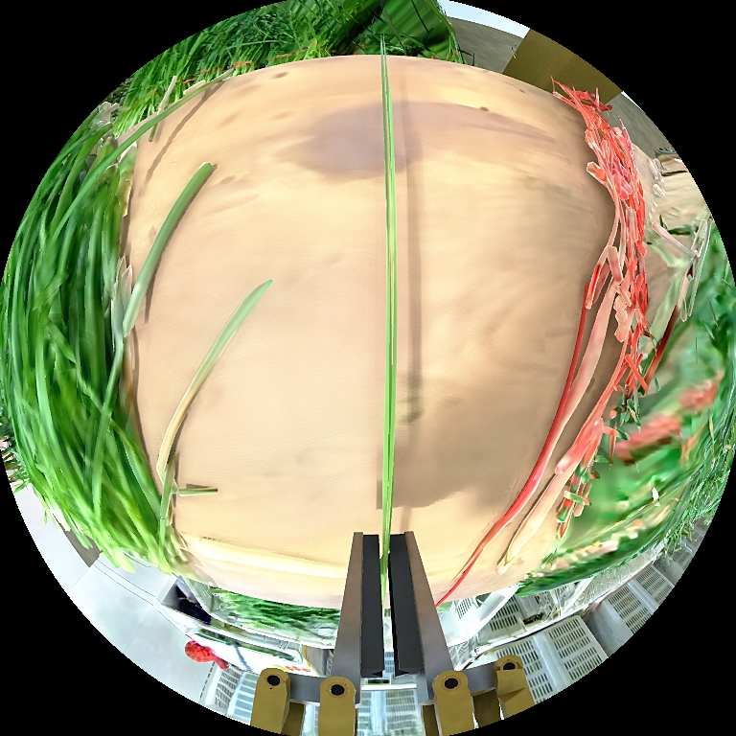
the thin red strand at column 560, row 411 range from camera ... 12.6 centimetres
the long green plant at column 385, row 526 depth value ... 9.1 centimetres
nearest to cam (the point at column 195, row 584|the point at column 643, row 275) ... The point at column 643, row 275
